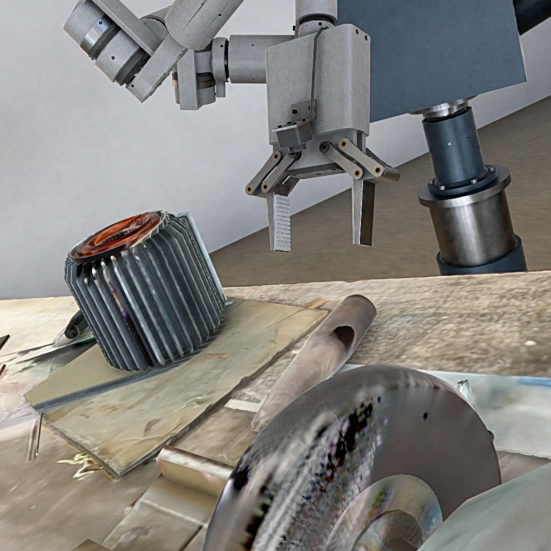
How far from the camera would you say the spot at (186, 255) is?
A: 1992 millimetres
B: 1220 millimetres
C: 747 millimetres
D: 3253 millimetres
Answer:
C
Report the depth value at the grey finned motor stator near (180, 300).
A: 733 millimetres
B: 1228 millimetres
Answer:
A
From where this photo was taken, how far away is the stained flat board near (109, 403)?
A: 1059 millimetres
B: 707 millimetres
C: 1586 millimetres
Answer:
B
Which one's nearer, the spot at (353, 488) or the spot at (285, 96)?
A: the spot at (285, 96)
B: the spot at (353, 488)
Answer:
B
